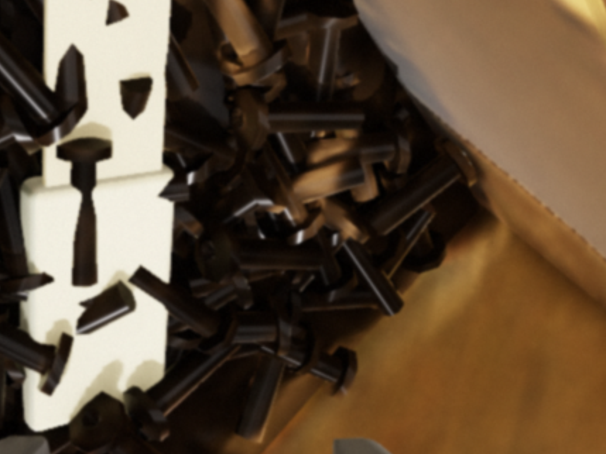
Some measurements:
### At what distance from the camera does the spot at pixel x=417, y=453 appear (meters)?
~0.207 meters.

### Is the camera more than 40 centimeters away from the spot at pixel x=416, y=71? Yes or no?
No.

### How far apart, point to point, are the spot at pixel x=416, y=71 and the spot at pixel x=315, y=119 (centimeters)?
~2.2 centimeters.

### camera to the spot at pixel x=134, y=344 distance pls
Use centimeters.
~18.7 centimeters.

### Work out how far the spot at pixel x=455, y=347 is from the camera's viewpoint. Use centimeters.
~21.9 centimeters.

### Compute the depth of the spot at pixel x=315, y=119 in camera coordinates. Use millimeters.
~190 millimeters.

